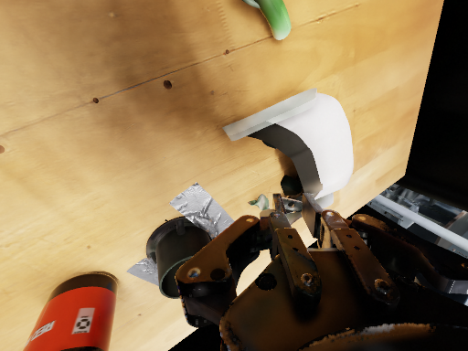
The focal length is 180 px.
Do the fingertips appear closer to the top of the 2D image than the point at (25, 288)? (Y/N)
Y.

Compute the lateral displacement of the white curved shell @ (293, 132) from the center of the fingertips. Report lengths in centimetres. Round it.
2 cm right.

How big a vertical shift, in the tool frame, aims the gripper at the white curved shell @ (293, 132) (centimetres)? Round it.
Moving 6 cm up aligns it.

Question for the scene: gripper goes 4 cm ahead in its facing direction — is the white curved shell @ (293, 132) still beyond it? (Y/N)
Y.

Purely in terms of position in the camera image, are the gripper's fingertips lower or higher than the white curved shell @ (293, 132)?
The gripper's fingertips are lower in the camera image.

